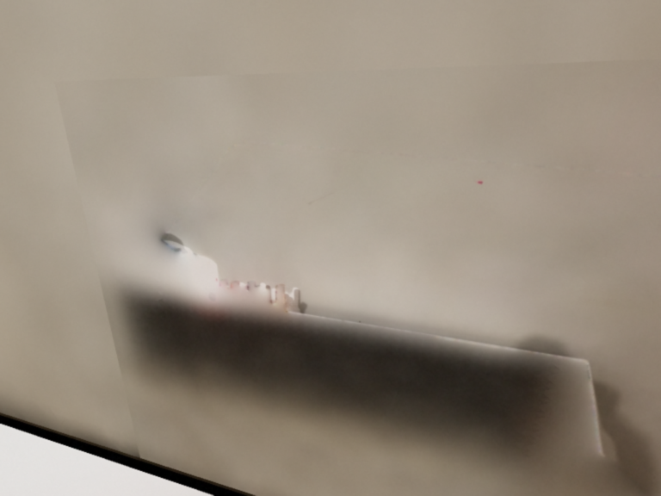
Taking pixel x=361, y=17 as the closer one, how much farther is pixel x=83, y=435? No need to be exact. 64 centimetres
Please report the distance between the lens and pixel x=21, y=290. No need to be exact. 101 centimetres
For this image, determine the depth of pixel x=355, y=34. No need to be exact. 54 centimetres
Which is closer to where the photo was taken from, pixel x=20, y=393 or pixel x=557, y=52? pixel x=557, y=52
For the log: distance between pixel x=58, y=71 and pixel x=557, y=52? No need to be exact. 105 centimetres
